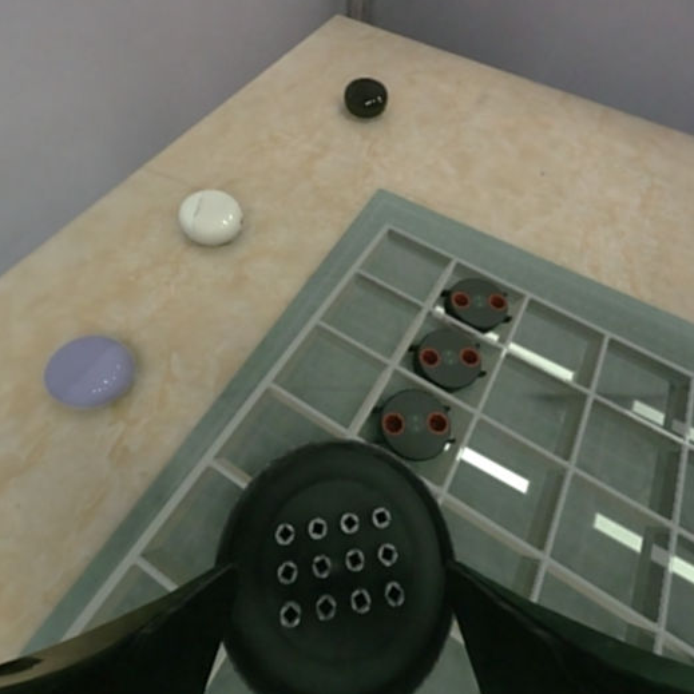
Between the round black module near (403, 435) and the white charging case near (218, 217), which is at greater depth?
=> white charging case
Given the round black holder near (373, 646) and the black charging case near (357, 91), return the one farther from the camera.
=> black charging case
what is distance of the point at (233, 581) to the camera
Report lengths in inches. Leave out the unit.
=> 3.9
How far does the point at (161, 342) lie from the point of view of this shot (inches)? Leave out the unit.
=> 8.1
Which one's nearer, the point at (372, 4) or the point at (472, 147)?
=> point at (472, 147)
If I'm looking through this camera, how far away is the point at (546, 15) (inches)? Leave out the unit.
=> 16.0
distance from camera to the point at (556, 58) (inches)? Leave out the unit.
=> 16.8
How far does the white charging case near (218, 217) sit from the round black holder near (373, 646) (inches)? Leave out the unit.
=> 11.3
